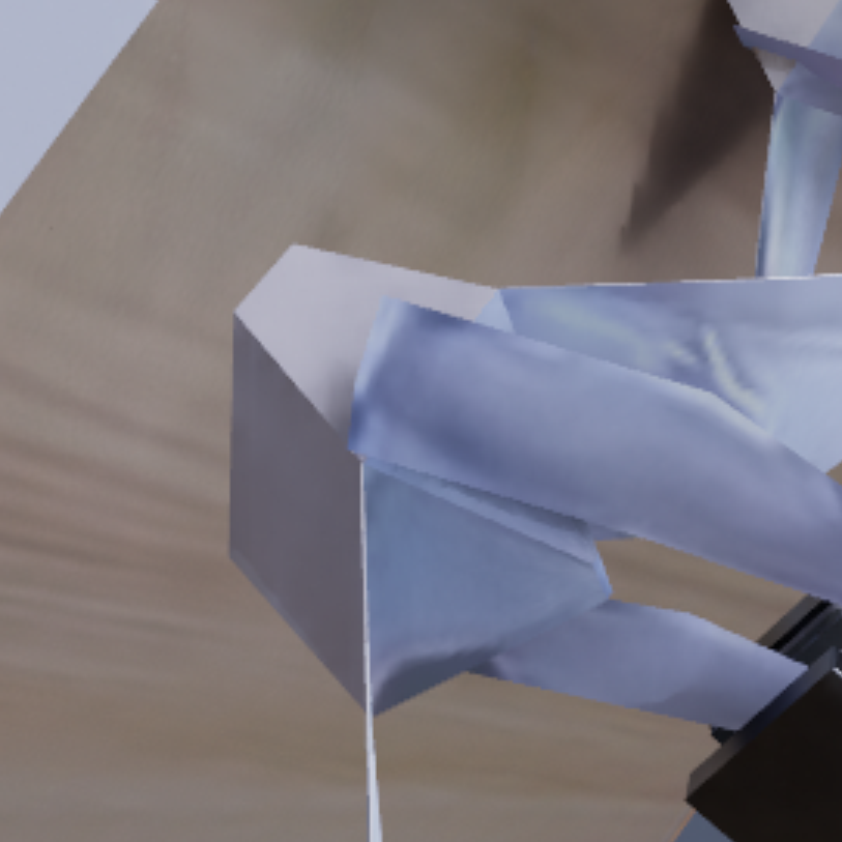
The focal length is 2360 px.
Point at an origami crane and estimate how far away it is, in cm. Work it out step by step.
Pixel: (582, 408)
Opposite edges: (233, 349), (691, 720)
Span in pixels = √((691 - 233)² + (720 - 349)²) = 589 px
True span ≈ 6.5 cm
Depth = focal length × true span / span in pixels = 2360 × 6.5 / 589 = 26.0 cm
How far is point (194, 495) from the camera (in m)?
0.51
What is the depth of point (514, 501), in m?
0.24
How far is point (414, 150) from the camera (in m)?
0.48
